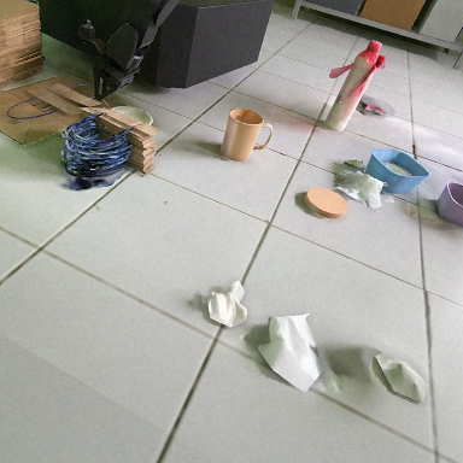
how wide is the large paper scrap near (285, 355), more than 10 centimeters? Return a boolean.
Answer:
false
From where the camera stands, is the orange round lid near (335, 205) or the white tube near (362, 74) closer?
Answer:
the orange round lid
